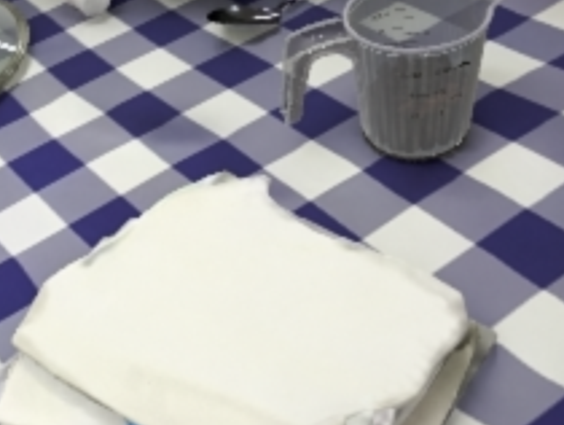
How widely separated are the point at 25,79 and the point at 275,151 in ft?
0.74

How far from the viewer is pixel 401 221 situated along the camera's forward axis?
523mm

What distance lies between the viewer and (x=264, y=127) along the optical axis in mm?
599

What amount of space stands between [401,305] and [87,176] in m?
0.24

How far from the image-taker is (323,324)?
1.376ft

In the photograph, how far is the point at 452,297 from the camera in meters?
0.43

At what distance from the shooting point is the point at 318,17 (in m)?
0.70

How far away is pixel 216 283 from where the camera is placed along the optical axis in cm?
43.4

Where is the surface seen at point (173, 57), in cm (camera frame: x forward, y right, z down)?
(67.4, -8.3, -11.9)

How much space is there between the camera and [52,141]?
609 millimetres

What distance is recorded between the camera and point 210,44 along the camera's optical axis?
2.242ft

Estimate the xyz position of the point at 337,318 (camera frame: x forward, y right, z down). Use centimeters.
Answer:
(42.2, 2.4, 4.8)

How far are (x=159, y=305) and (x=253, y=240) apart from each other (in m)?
0.06
